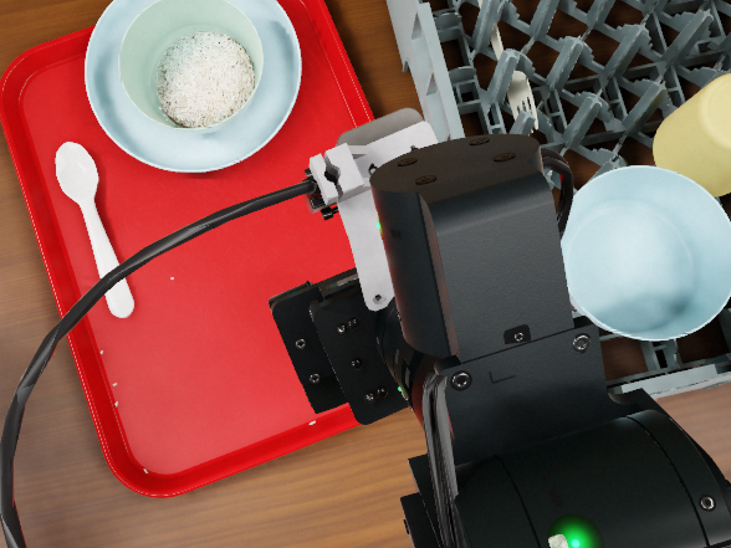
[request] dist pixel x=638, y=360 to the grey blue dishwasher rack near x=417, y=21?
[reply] 12.9 in
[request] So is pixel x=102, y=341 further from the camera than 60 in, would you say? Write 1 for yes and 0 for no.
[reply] 0
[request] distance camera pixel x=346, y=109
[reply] 27.7 in
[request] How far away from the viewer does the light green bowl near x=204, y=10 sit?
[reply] 26.7 in
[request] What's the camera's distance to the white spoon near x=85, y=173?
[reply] 27.1 in
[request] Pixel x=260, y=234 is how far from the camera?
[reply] 26.8 in
